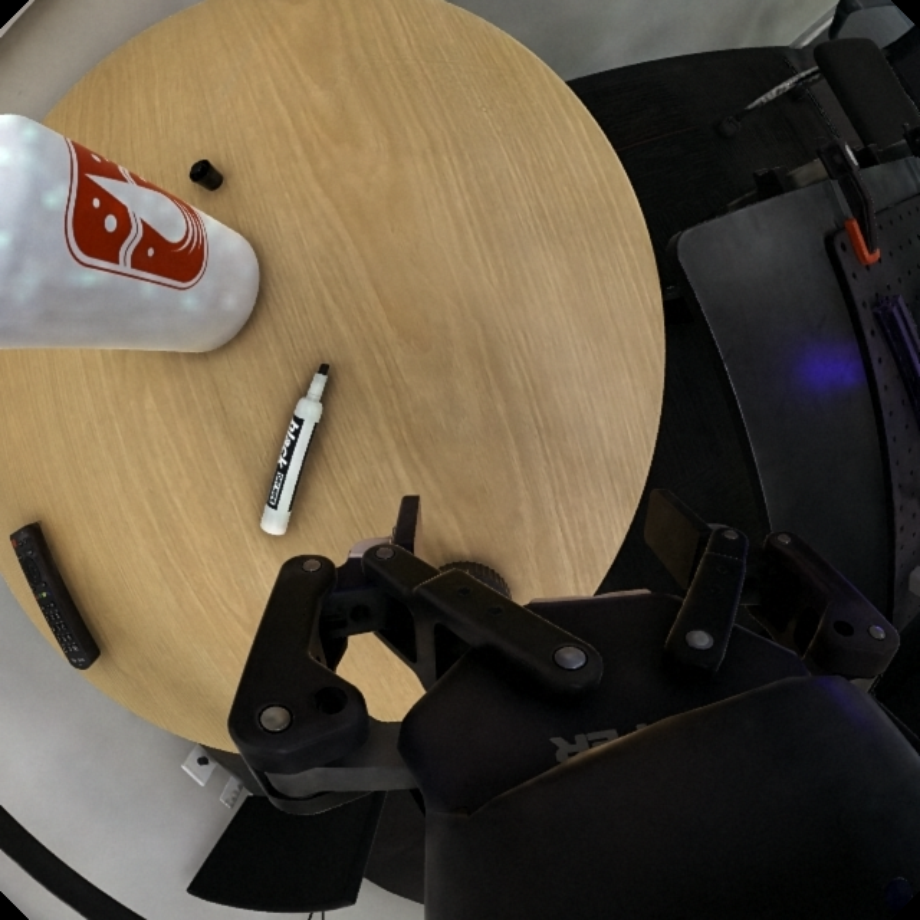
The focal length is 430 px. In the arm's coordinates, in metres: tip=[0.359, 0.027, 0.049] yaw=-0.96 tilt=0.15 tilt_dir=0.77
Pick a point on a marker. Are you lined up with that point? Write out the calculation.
Marker: pixel (291, 475)
Spot straight below the gripper: (505, 452)
Gap right in the picture ~ -0.137 m
Gap up in the picture ~ -0.010 m
Picture right, in the arm's axes = (cos(yaw), sin(yaw)) = (cos(-0.96), sin(-0.96)) = (0.574, -0.819)
Picture up, in the arm's axes = (-sin(yaw), cos(yaw)) = (0.819, 0.574)
Move = gap right * picture right + gap up * picture up = -0.137 * (0.574, -0.819) + (-0.010) * (0.819, 0.574) = (-0.087, 0.106) m
Goal = tip + move = (0.359, 0.027) + (-0.087, 0.106) = (0.272, 0.133) m
Distance to move = sqrt((-0.087)**2 + 0.106**2) = 0.137 m
Lined up (within 0.02 m)? 0.137 >= 0.02, so no
